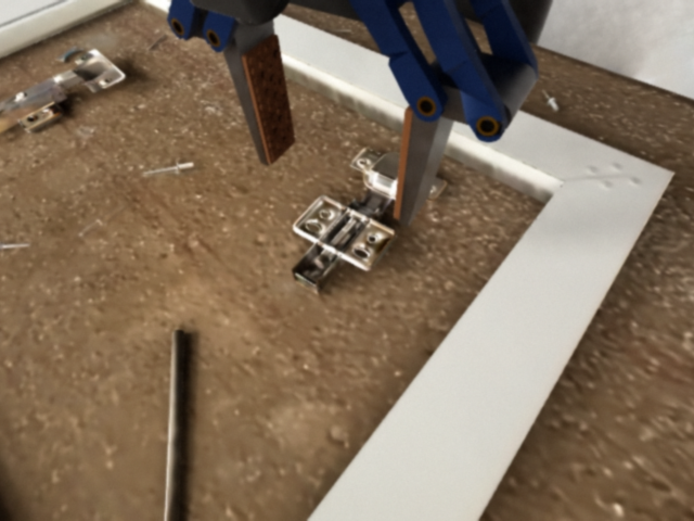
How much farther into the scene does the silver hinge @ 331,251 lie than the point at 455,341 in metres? 0.042
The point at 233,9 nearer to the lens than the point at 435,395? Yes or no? Yes.
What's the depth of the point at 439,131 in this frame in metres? 0.131
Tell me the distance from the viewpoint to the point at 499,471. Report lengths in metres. 0.146
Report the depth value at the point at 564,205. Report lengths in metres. 0.217
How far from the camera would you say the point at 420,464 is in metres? 0.148
